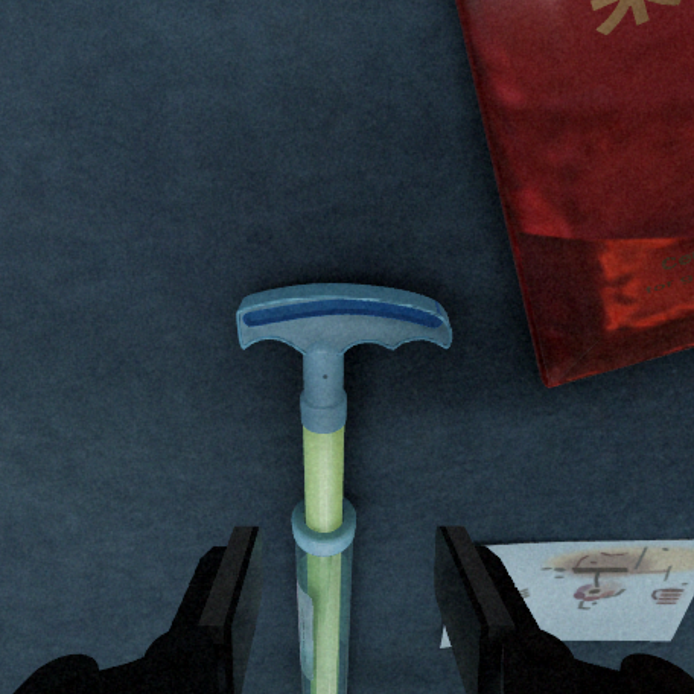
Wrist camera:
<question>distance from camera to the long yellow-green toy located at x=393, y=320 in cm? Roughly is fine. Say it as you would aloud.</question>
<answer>seventeen centimetres</answer>
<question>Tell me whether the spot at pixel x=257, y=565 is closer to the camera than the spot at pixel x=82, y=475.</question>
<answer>yes</answer>
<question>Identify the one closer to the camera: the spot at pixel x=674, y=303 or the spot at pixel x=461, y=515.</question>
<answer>the spot at pixel x=674, y=303</answer>
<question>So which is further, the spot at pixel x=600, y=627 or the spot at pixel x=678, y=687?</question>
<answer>the spot at pixel x=600, y=627</answer>
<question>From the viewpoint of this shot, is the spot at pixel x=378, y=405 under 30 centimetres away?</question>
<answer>yes</answer>
